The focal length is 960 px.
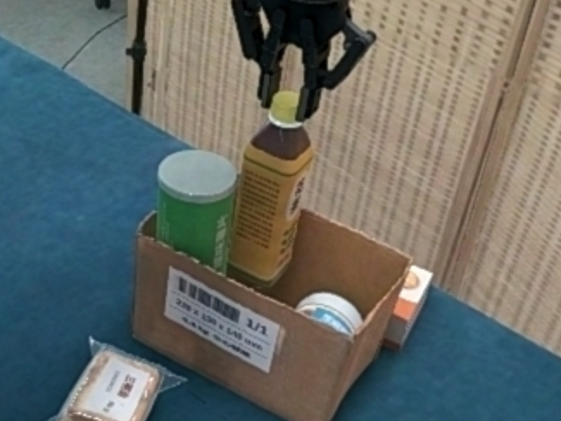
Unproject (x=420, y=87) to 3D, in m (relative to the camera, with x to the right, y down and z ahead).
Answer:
(0.254, -0.227, 1.784)

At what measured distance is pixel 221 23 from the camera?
83.54 inches

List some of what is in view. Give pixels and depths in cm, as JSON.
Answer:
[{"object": "wrapped sandwich pack", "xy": [100, 390], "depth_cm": 87.0}, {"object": "brown cardboard box", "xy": [164, 318], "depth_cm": 96.9}, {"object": "yellow tea bottle", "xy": [259, 216], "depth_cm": 94.2}]

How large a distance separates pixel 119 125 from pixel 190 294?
18.52 inches

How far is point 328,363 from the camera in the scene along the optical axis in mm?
884

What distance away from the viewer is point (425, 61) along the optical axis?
1.75m

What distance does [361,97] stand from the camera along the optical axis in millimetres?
1913

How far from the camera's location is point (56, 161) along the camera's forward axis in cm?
124.3

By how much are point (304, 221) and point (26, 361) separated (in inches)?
12.56

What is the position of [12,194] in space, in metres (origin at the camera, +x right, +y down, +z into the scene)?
(-0.335, -0.021, 1.176)

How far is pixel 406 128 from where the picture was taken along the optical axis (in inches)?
72.66

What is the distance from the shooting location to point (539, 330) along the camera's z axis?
1755mm

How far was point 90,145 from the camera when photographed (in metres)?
1.28
